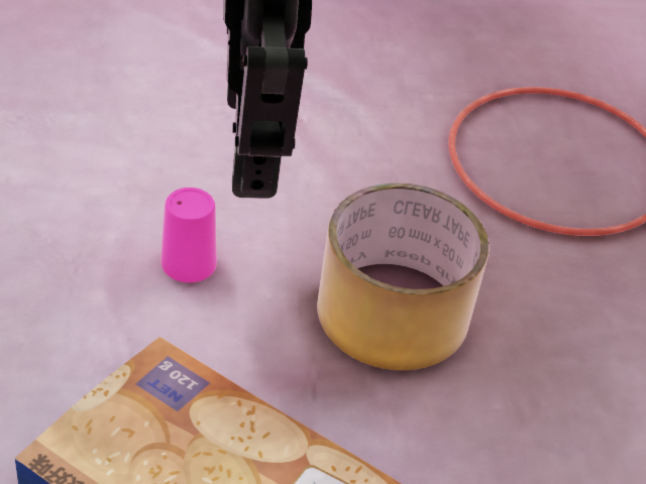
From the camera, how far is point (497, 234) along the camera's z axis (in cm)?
72.0

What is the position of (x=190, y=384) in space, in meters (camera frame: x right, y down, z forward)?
(-0.062, 0.066, 0.555)

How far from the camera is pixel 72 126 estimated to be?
753 millimetres

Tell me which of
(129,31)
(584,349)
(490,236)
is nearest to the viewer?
(584,349)

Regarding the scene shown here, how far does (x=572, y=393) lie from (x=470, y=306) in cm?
7.3

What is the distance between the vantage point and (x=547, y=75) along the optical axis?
0.844 metres

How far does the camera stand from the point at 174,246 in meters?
0.650

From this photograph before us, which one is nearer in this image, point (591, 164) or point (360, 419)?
point (360, 419)

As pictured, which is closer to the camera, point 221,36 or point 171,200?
point 171,200

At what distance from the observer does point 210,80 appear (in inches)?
31.57

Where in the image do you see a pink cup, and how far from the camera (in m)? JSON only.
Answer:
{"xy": [180, 250], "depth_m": 0.650}

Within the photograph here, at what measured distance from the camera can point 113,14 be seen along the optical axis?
846mm

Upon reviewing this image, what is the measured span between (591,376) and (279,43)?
0.267 meters

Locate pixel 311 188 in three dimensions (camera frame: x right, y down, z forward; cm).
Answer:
(-0.7, -3.3, 73.4)

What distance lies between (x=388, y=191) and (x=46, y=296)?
194 mm

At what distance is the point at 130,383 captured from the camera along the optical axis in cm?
55.2

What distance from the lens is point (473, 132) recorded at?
789 millimetres

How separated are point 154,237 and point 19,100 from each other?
0.153m
